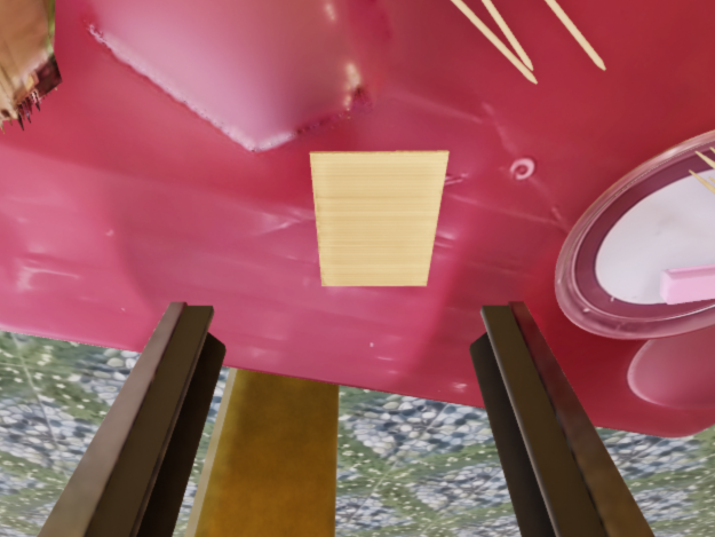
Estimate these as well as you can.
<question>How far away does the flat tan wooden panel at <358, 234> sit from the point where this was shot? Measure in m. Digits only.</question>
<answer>0.222</answer>
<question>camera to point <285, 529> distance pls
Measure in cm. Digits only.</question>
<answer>45.7</answer>
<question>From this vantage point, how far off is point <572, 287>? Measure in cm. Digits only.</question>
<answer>25.1</answer>
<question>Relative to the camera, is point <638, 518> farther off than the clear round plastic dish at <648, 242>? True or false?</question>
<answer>False.</answer>
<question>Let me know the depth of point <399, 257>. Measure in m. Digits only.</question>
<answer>0.233</answer>
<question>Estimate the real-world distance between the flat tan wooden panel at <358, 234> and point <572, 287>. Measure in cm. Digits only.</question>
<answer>13.8</answer>
